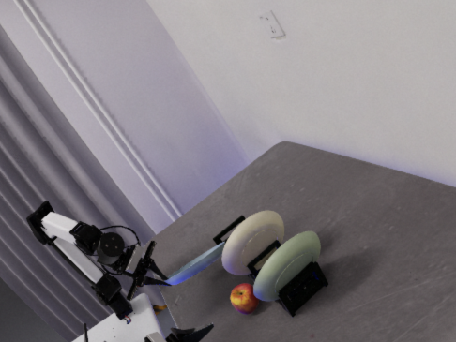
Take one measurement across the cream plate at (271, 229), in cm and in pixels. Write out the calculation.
Actual size ≈ 19.1 cm
Edges: (224, 268), (279, 215)
Size in pixels = √((279 − 224)² + (268 − 215)²) = 76 px
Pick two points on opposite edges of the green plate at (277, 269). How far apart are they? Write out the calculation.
Actual size ≈ 18.7 cm
Edges: (255, 296), (317, 235)
Size in pixels = √((317 − 255)² + (296 − 235)²) = 87 px
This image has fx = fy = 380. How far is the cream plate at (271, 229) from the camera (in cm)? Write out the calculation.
Depth = focal length × actual size ÷ size in pixels = 380 × 19.1 ÷ 76 = 95.5 cm
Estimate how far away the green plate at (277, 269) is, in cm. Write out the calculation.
Depth = focal length × actual size ÷ size in pixels = 380 × 18.7 ÷ 87 = 81.7 cm
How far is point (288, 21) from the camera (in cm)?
101.4
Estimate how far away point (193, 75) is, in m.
2.152
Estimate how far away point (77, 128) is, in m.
2.024
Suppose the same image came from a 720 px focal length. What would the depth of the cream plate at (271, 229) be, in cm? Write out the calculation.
Depth = focal length × actual size ÷ size in pixels = 720 × 19.1 ÷ 76 = 180.9 cm
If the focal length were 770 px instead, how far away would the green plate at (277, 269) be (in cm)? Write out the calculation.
Depth = focal length × actual size ÷ size in pixels = 770 × 18.7 ÷ 87 = 165.5 cm
